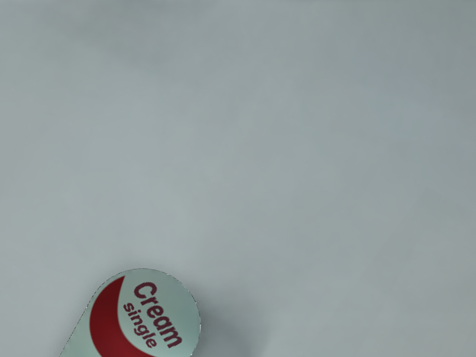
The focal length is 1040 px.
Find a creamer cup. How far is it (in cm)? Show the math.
Pixel: (161, 318)
Edges: (77, 323), (200, 325)
Span in pixels = √((200 − 77)² + (325 − 323)²) = 123 px
Actual span ≈ 3.7 cm
Distance = focal length × actual span / span in pixels = 1040 × 3.7 / 123 = 31.3 cm
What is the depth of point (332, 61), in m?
0.371
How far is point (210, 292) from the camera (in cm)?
34.4
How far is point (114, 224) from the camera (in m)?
0.349
